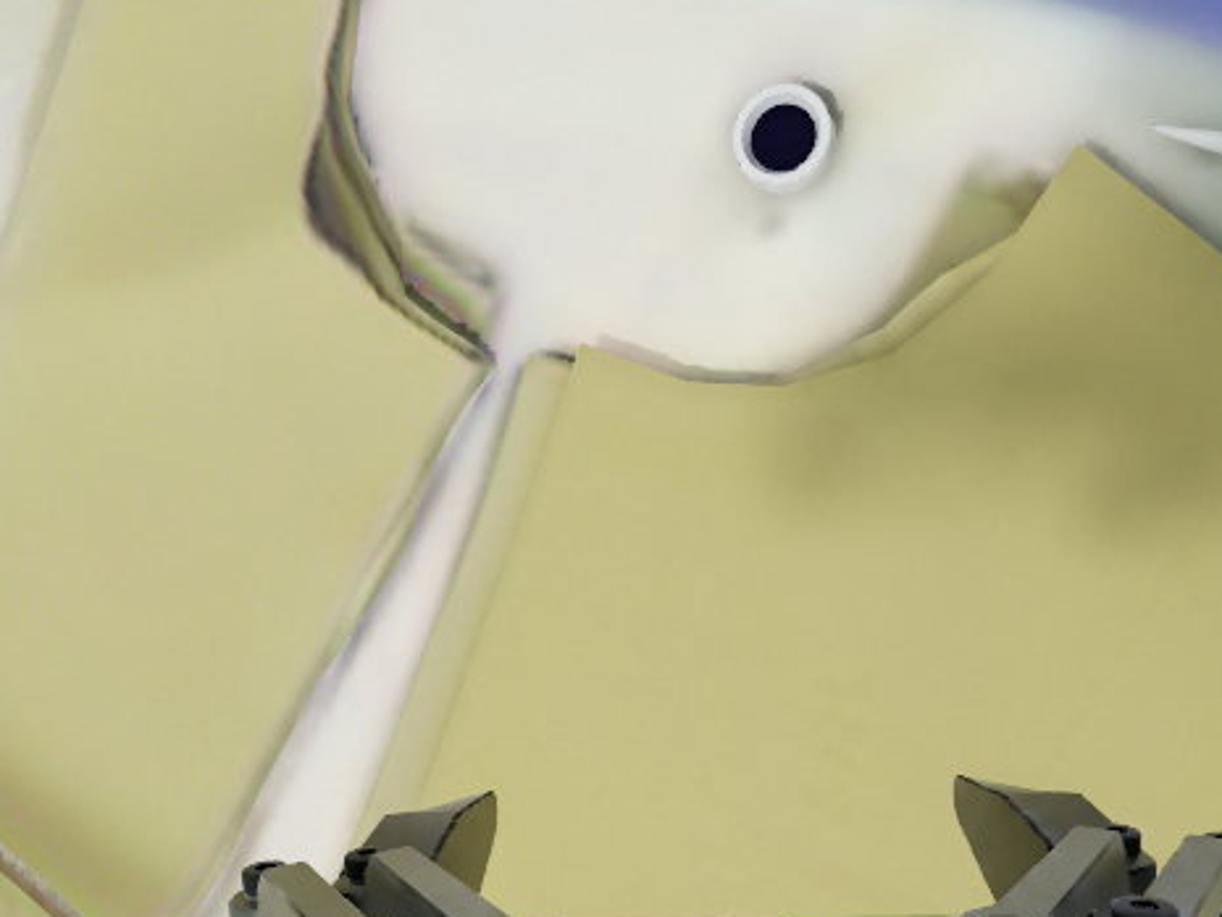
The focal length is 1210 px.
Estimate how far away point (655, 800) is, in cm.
38.8
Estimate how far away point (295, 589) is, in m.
0.427
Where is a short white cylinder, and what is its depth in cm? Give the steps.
Position in the image: (768, 140)
Endpoints: (747, 175), (822, 101)
Apparent size = √((822 - 747)² + (175 - 101)²) = 105 px
Physical size ≈ 3.1 cm
Distance from the camera = focal length × physical size / apparent size = 1210 × 3.1 / 105 = 35.7 cm
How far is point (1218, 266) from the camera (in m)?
0.332
